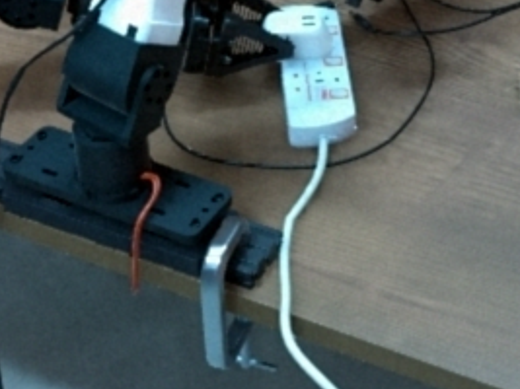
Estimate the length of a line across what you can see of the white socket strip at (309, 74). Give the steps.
Actual size ≈ 6.2 cm
Edges: (282, 78), (346, 71)
Size in pixels = √((346 - 282)² + (78 - 71)²) = 64 px
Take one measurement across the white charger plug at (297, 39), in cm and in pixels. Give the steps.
Actual size ≈ 4.8 cm
Edges: (296, 11), (299, 59)
Size in pixels = √((299 - 296)² + (59 - 11)²) = 48 px
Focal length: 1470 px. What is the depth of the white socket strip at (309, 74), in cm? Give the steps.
Depth = focal length · actual size / size in pixels = 1470 · 6.2 / 64 = 142.4 cm
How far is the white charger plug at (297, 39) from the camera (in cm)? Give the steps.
Depth = focal length · actual size / size in pixels = 1470 · 4.8 / 48 = 147.0 cm
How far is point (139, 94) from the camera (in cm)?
118.3
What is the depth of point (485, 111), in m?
1.432
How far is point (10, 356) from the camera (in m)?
2.225
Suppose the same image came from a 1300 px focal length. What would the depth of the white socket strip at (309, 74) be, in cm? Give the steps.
Depth = focal length · actual size / size in pixels = 1300 · 6.2 / 64 = 125.9 cm
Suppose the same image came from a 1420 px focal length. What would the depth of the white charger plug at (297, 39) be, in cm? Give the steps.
Depth = focal length · actual size / size in pixels = 1420 · 4.8 / 48 = 142.0 cm
